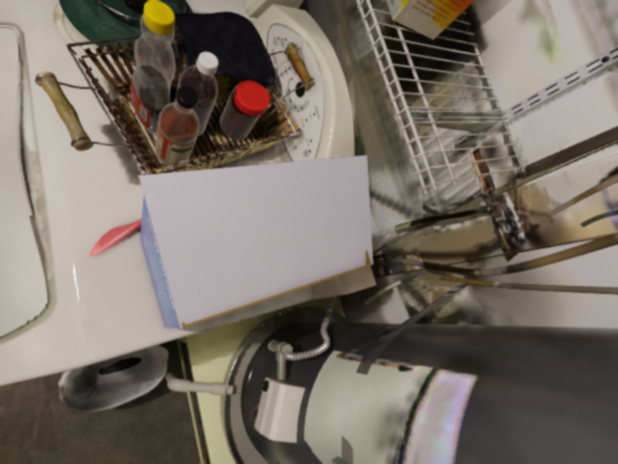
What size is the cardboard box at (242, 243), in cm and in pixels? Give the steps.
Real span ≈ 33.1 cm
Edge pixels: (143, 253), (371, 232)
Span in the image = √((371 - 143)² + (253 - 232)²) = 229 px
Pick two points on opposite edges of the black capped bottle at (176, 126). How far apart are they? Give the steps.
Real span ≈ 6.3 cm
Edge pixels: (157, 126), (198, 126)
Span in the image = 198 - 157 = 41 px
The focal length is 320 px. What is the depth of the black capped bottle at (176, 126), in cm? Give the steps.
Depth = focal length · real span / span in the image = 320 · 6.3 / 41 = 49.2 cm
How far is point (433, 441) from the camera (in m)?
0.407
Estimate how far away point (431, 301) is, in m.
0.963
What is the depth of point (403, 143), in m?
0.930
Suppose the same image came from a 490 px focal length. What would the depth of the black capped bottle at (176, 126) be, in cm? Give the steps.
Depth = focal length · real span / span in the image = 490 · 6.3 / 41 = 75.3 cm
